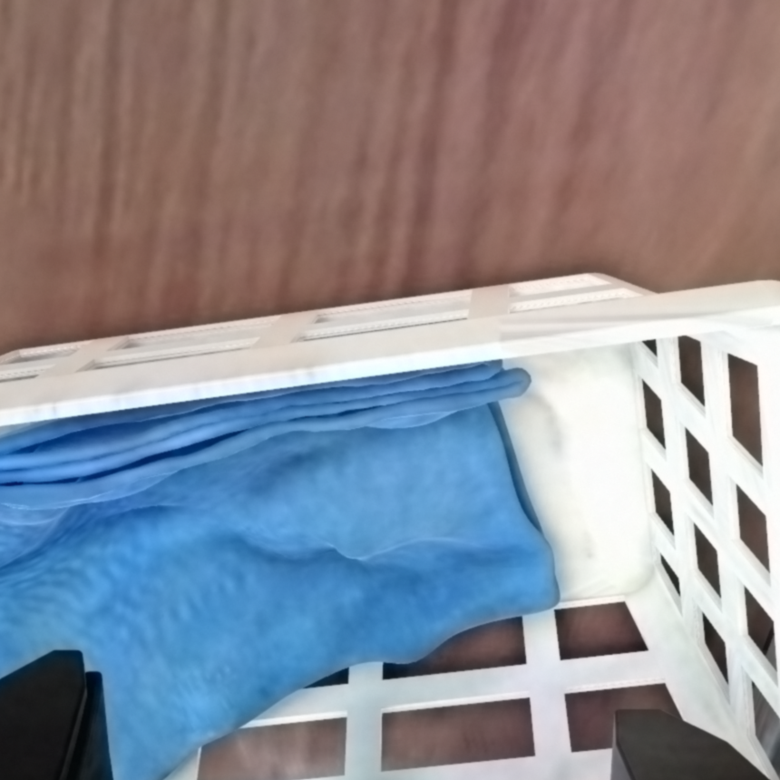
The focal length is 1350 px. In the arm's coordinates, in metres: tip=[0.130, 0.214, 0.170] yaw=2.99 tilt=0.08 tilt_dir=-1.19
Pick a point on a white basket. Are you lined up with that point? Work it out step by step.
White basket: at (587, 329)
Spot straight below the gripper: (398, 390)
Gap right in the picture: about 0.024 m
Gap up in the picture: about 0.036 m
Picture right, in the arm's axes = (cos(yaw), sin(yaw)) = (cos(2.99), sin(2.99)) = (-0.989, 0.151)
Picture up, in the arm's axes = (-sin(yaw), cos(yaw)) = (-0.151, -0.989)
Move = gap right * picture right + gap up * picture up = 0.024 * (-0.989, 0.151) + 0.036 * (-0.151, -0.989) = (-0.029, -0.032) m
Target = tip + move = (0.130, 0.214) + (-0.029, -0.032) = (0.101, 0.182) m
Length of the move = sqrt((-0.029)^2 + (-0.032)^2) = 0.043 m
Lined up (within 0.02 m)? 0.043 >= 0.02, so no
